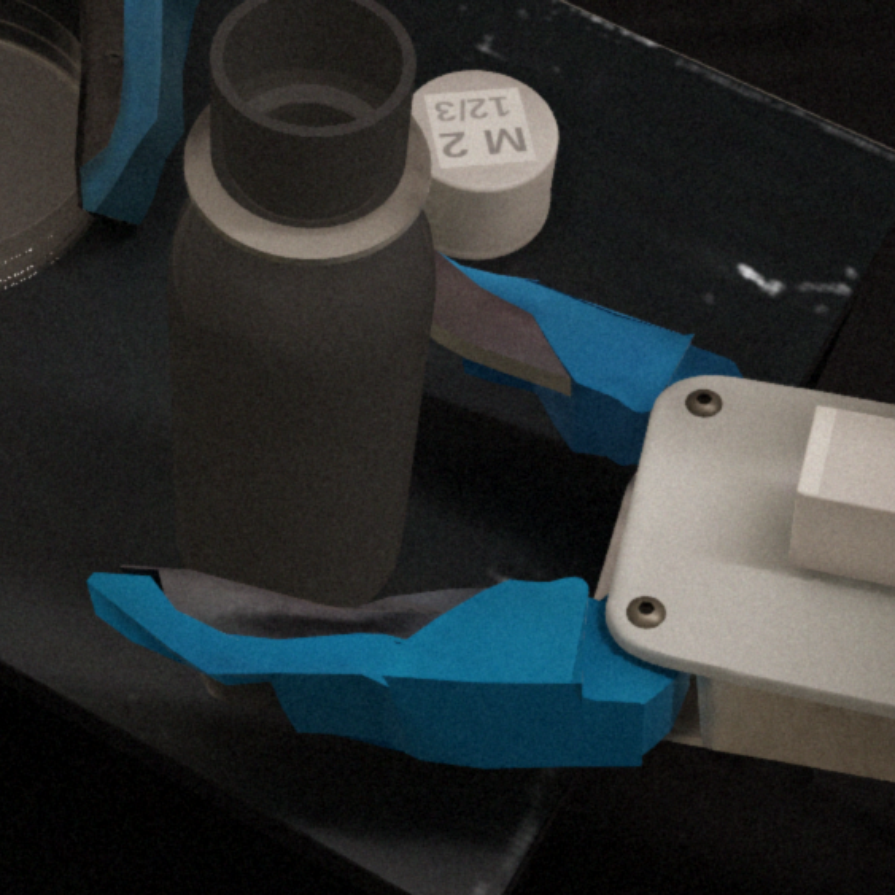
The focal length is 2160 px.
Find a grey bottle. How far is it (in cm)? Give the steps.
Location: (264, 469)
Endpoints: (168, 303), (433, 303)
Size in pixels = 433 - 168 = 265 px
True size ≈ 5.0 cm
Distance = focal length × true size / size in pixels = 2160 × 5.0 / 265 = 40.8 cm
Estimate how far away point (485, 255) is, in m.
0.545
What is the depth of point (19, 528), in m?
0.497
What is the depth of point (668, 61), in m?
0.586
